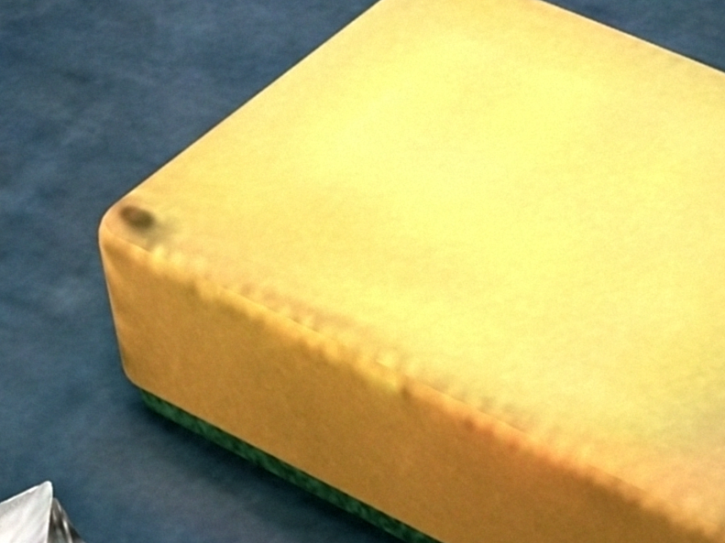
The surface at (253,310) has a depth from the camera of 44.6 centimetres.
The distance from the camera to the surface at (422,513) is 44.4 centimetres.
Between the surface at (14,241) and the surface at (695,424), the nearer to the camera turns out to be the surface at (695,424).
